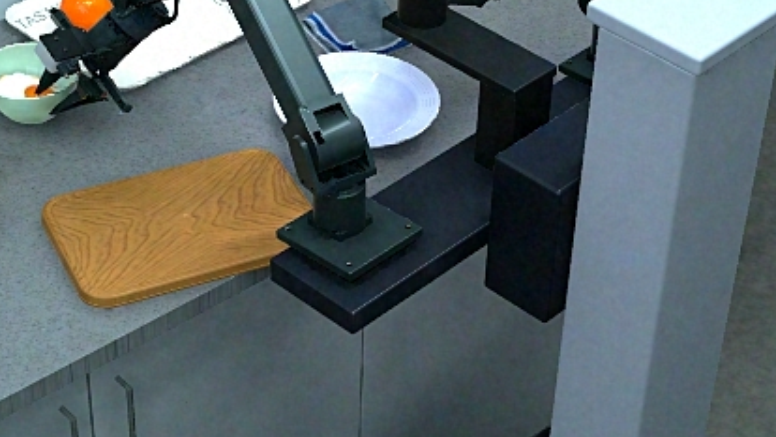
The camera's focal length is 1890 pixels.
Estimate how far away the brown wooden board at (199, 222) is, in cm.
237.9
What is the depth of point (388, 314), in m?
2.632
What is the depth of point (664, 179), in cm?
202.8
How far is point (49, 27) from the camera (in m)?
2.696
